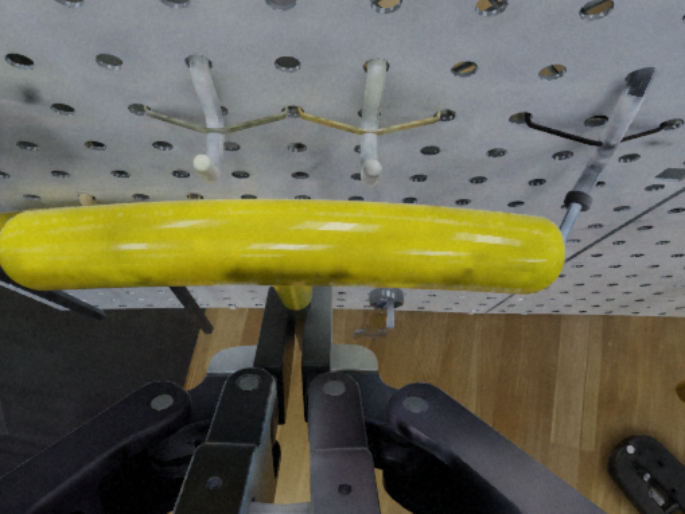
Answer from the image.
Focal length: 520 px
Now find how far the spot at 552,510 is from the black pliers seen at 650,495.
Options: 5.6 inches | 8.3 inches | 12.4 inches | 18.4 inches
18.4 inches
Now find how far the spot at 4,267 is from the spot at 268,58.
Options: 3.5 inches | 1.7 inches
3.5 inches
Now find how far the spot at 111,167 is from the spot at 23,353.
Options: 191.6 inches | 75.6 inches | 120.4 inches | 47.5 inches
47.5 inches
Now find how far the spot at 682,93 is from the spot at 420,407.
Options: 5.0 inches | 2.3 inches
5.0 inches
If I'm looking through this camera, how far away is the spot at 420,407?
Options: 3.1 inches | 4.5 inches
4.5 inches
